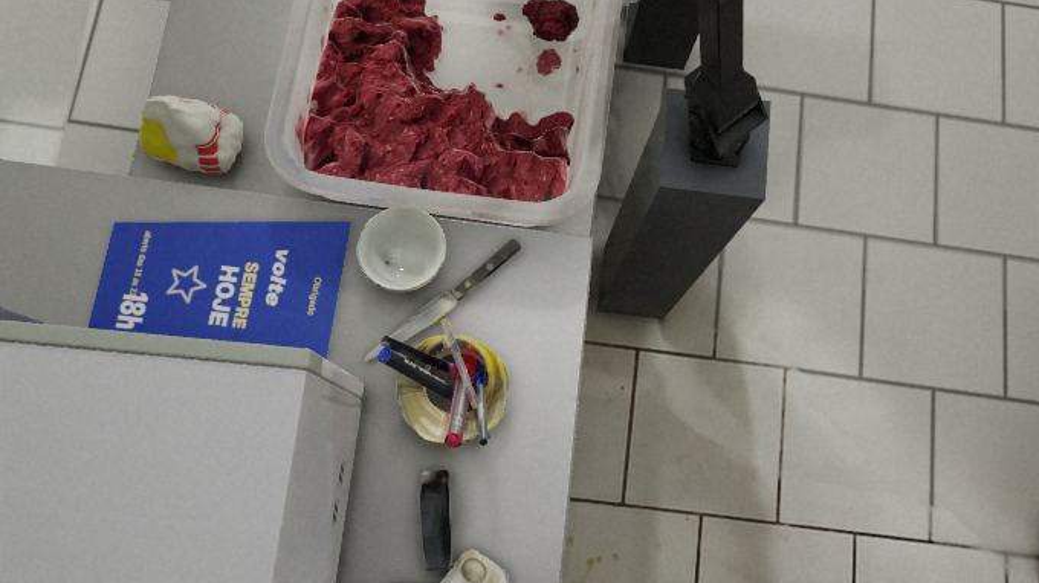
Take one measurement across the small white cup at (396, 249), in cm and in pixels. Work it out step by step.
Physical size ~ 10.2 cm
Opposite edges: (357, 249), (445, 249)
Apparent size = 445 - 357 = 88 px
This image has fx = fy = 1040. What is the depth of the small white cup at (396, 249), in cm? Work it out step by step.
Depth = focal length * physical size / apparent size = 1040 * 10.2 / 88 = 120.5 cm
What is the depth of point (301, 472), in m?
0.946
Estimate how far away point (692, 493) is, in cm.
209.9
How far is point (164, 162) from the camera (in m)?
1.305
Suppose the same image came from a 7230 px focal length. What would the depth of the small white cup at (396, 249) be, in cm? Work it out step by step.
Depth = focal length * physical size / apparent size = 7230 * 10.2 / 88 = 838.0 cm
